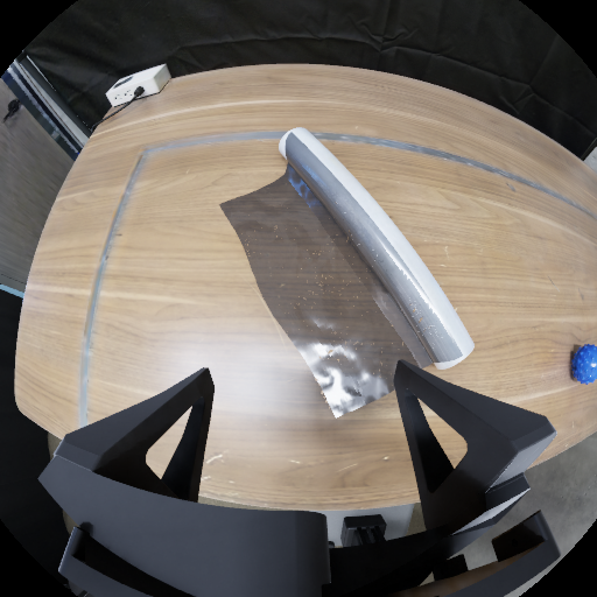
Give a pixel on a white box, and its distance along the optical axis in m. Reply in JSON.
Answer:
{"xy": [118, 92], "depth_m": 0.331}

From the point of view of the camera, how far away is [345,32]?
0.289 m

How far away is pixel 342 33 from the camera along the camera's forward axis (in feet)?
0.959

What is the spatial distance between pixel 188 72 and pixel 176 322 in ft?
1.853

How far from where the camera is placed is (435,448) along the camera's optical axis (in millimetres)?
83

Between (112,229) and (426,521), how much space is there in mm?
423

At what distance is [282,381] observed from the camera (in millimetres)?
237

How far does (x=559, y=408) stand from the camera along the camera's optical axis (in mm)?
212

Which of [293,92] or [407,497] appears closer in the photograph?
[407,497]

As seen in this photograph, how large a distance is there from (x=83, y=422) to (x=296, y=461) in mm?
277

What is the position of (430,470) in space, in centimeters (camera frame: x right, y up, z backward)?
(5.3, -6.9, -7.7)

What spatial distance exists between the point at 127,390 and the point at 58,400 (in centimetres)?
14.7

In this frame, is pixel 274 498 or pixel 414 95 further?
pixel 414 95

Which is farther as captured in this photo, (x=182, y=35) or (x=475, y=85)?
(x=475, y=85)

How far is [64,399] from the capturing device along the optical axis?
22.6 centimetres

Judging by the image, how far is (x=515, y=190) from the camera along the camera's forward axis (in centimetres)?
29.8

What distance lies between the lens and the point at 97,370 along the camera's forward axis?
23.7 cm

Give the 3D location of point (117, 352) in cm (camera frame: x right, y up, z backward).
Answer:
(-21.2, -6.4, -24.3)
